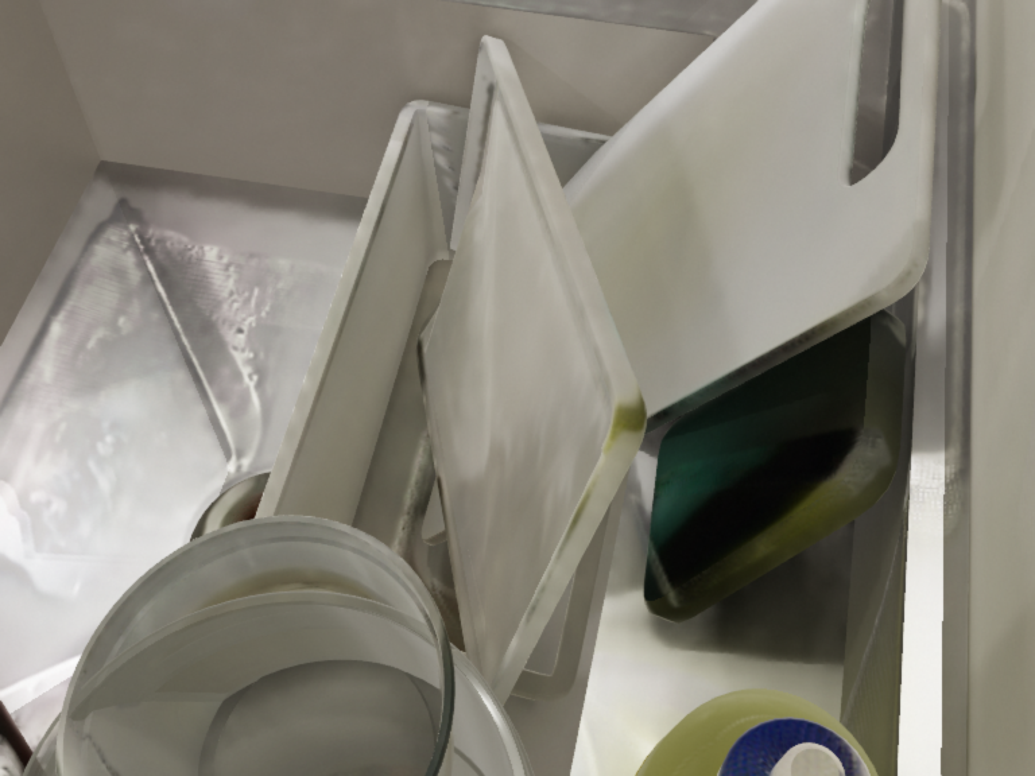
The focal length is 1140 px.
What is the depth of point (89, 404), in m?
0.735
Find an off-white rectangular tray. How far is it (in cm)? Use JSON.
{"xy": [526, 508], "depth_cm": 50.1}
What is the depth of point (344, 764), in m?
0.504
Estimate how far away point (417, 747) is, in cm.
50.3
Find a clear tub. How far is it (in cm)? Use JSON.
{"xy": [235, 647], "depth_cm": 50.0}
